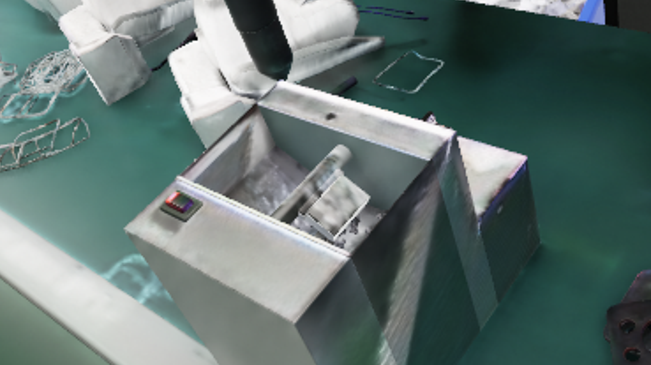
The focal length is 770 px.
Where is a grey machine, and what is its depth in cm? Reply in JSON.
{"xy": [336, 351], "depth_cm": 36.7}
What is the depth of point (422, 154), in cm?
39.1
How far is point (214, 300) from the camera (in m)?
0.40
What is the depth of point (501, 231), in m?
0.47
